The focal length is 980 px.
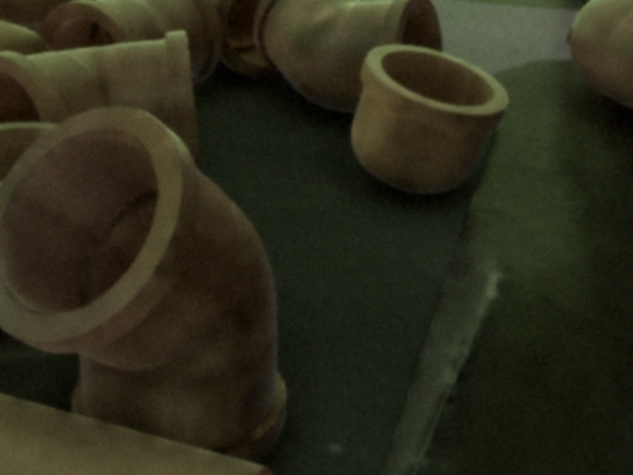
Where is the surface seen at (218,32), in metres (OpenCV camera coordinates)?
(-0.029, -0.061, 0.291)

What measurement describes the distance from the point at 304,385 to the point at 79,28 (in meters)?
0.149

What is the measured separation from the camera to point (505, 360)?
0.619ft

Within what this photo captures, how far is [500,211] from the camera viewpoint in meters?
0.243

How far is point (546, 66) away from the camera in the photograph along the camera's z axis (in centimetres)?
34.2

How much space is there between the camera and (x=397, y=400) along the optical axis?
0.575ft

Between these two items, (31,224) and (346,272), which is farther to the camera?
(346,272)

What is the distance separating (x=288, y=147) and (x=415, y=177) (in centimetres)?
4.6

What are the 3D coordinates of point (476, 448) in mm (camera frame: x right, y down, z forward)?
(27, 35, 166)

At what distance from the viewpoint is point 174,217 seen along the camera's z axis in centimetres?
12.7

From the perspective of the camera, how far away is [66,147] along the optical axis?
0.143 m

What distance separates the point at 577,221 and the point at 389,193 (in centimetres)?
4.6

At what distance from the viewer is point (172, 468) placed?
120mm

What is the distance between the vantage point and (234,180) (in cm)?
25.0

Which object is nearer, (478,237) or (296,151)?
(478,237)

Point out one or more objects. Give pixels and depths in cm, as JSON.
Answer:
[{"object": "beige end cap", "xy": [401, 109], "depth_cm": 22.8}, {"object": "beige elbow pipe fitting", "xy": [76, 250], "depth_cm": 15.5}]

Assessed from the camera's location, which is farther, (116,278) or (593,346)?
(593,346)

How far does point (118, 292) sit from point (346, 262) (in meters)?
0.096
